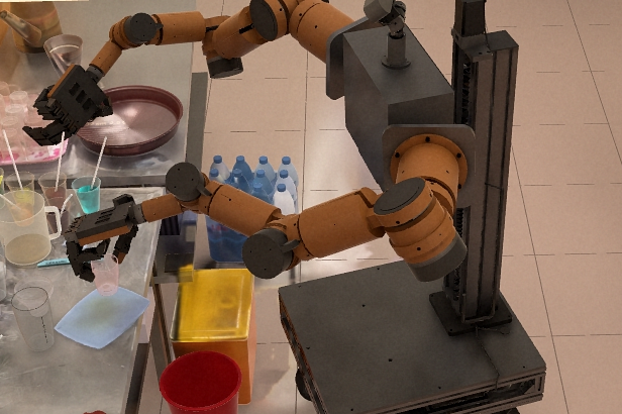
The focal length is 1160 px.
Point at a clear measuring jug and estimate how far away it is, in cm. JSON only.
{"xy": [22, 220], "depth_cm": 279.9}
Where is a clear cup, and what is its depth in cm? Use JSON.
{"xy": [31, 313], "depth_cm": 256.9}
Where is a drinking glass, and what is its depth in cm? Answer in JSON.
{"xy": [103, 266], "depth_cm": 275.6}
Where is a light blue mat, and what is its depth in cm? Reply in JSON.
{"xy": [99, 323], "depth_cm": 271.8}
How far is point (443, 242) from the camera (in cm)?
229.3
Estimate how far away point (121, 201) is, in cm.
269.9
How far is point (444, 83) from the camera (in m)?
2.602
